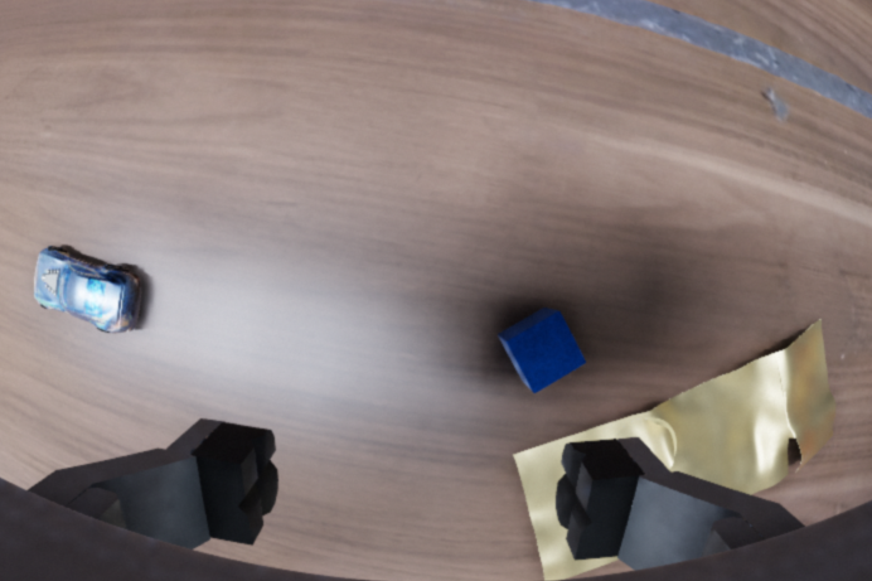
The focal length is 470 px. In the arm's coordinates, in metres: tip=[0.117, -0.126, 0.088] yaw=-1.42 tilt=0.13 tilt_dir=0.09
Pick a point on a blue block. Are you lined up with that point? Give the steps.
Blue block: at (536, 364)
Where the gripper would land: (422, 361)
Offset right in the image ≈ 0.045 m
Offset up in the image ≈ 0.004 m
Image right, in the arm's axes = (cos(yaw), sin(yaw)) = (cos(-1.42), sin(-1.42)) = (0.150, -0.989)
Image up, in the arm's axes = (-sin(yaw), cos(yaw)) = (0.989, 0.150)
Move = offset right × image right + offset up × image up = 0.045 × (0.150, -0.989) + 0.004 × (0.989, 0.150) = (0.011, -0.044) m
Goal = tip + move = (0.117, -0.126) + (0.011, -0.044) = (0.128, -0.170) m
Distance to move = √(0.011² + (-0.044)²) = 0.045 m
Lined up (within 0.02 m)? 0.045 ≥ 0.02, so no
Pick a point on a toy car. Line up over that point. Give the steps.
Toy car: at (59, 287)
Where the gripper would land: (422, 361)
Offset right in the image ≈ -0.189 m
Offset up in the image ≈ 0.021 m
Image right, in the arm's axes = (cos(yaw), sin(yaw)) = (cos(-1.42), sin(-1.42)) = (0.150, -0.989)
Image up, in the arm's axes = (-sin(yaw), cos(yaw)) = (0.989, 0.150)
Move = offset right × image right + offset up × image up = -0.189 × (0.150, -0.989) + 0.021 × (0.989, 0.150) = (-0.008, 0.190) m
Goal = tip + move = (0.117, -0.126) + (-0.008, 0.190) = (0.109, 0.064) m
Distance to move = √((-0.008)² + 0.190²) = 0.190 m
Lined up before the move (within 0.02 m)? 0.190 ≥ 0.02, so no
